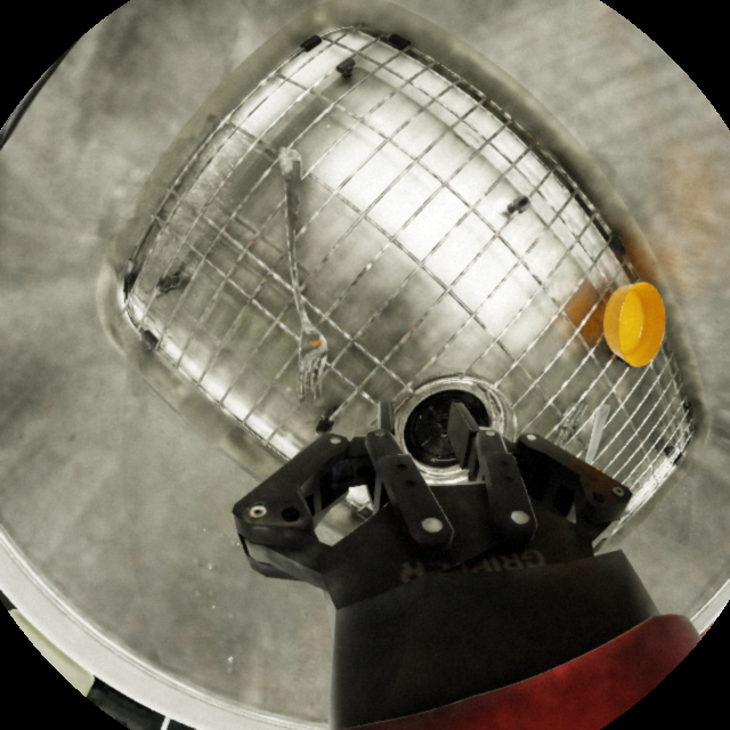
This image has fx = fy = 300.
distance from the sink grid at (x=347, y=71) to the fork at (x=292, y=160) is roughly 10.0 cm
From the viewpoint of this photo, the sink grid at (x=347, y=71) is 15.9 cm away.
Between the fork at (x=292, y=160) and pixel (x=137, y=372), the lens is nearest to the fork at (x=292, y=160).
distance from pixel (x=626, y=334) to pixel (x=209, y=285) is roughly 38.5 cm
